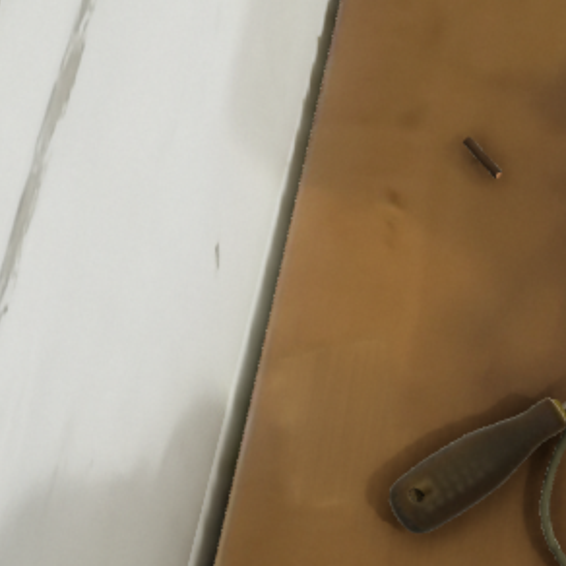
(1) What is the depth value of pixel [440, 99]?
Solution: Approximately 81.9 cm.
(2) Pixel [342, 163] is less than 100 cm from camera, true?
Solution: Yes.
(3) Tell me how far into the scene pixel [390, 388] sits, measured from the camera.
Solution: 77.3 cm, roughly.
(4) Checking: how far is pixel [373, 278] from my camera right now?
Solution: 79.2 cm.
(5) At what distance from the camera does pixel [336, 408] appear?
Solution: 77.3 cm or so.
